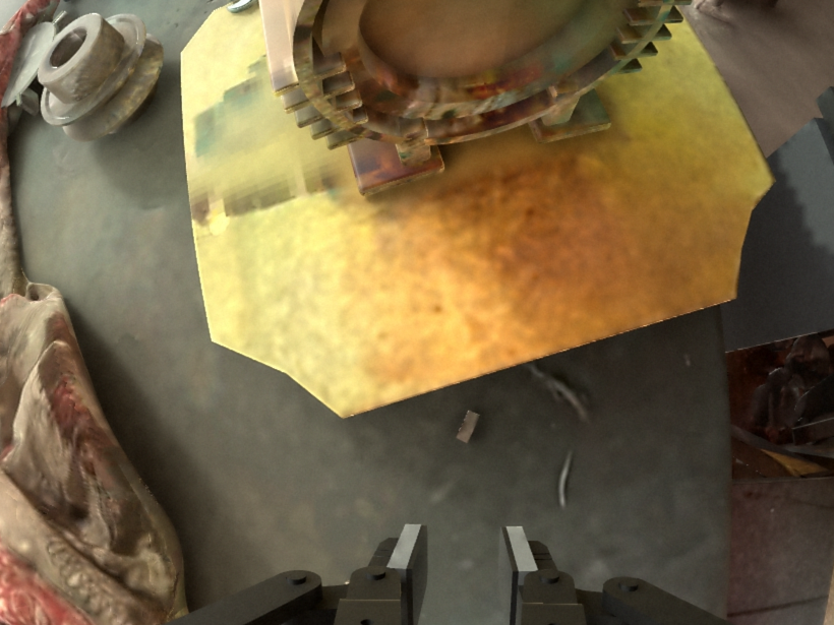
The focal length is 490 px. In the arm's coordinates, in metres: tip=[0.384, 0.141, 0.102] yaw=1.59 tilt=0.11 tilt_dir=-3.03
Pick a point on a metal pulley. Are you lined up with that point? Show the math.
Metal pulley: pixel (92, 50)
Going straight down, the gripper lands at: (466, 509)
Error right in the image: about -0.214 m
Error up in the image: about 0.239 m
Image right, in the arm's axes = (cos(yaw), sin(yaw)) = (cos(1.59), sin(1.59)) = (-0.019, 1.000)
Image up, in the arm's axes = (-sin(yaw), cos(yaw)) = (-1.000, -0.019)
Move = error right * image right + error up * image up = -0.214 * (-0.019, 1.000) + 0.239 * (-1.000, -0.019) = (-0.235, -0.219) m
Target = tip + move = (0.384, 0.141) + (-0.235, -0.219) = (0.149, -0.078) m
Length of the move = sqrt((-0.235)^2 + (-0.219)^2) = 0.321 m
Lined up (within 0.02 m)? 0.321 >= 0.02, so no
